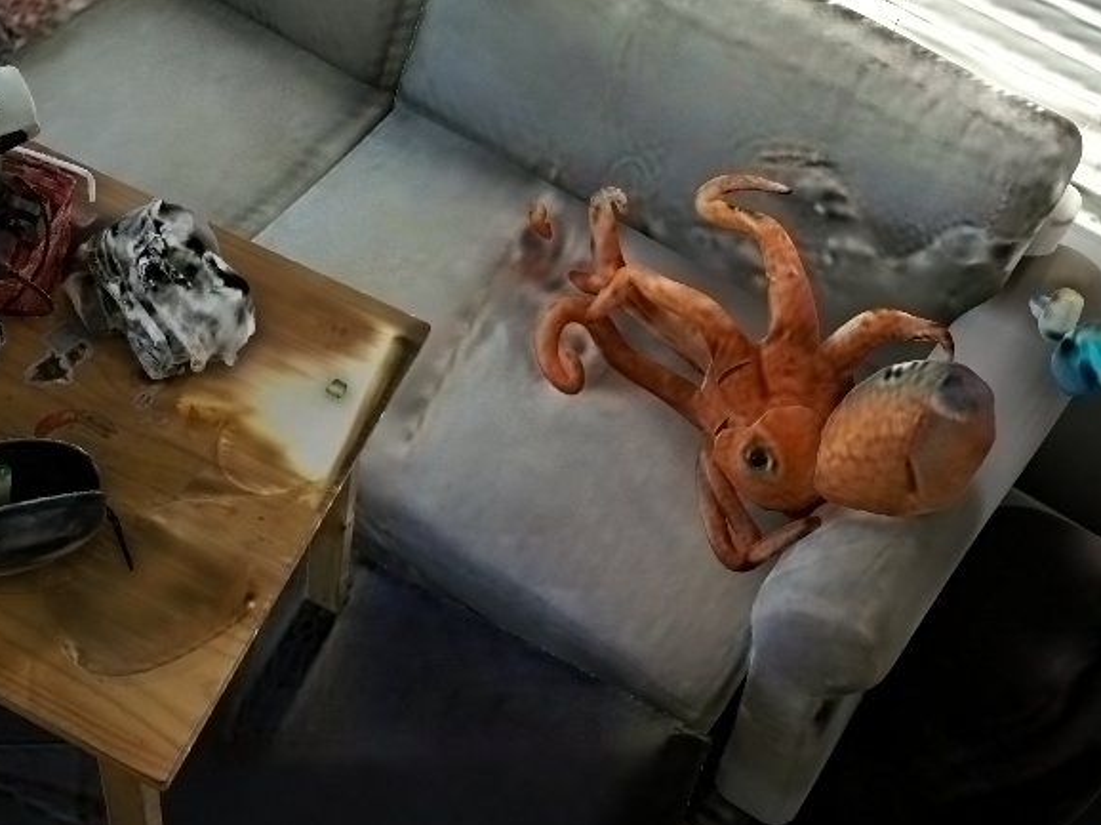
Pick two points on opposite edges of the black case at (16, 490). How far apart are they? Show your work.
True size ≈ 11.3 cm
Edges: (14, 438), (20, 571)
Apparent size = √((20 − 14)² + (571 − 438)²) = 133 px
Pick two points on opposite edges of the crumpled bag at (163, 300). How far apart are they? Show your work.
True size ≈ 15.7 cm
Edges: (111, 224), (205, 361)
Apparent size = √((205 − 111)² + (361 − 224)²) = 166 px
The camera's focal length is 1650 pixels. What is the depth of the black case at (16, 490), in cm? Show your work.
Distance = focal length × true size / apparent size = 1650 × 11.3 / 133 = 140.2 cm
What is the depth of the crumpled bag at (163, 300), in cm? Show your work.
Distance = focal length × true size / apparent size = 1650 × 15.7 / 166 = 156.1 cm
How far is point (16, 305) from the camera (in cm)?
149.6
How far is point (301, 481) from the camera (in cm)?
143.6
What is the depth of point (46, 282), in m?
1.53
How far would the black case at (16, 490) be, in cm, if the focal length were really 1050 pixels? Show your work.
Distance = focal length × true size / apparent size = 1050 × 11.3 / 133 = 89.2 cm
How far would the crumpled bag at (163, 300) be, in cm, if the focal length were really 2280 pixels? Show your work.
Distance = focal length × true size / apparent size = 2280 × 15.7 / 166 = 215.6 cm
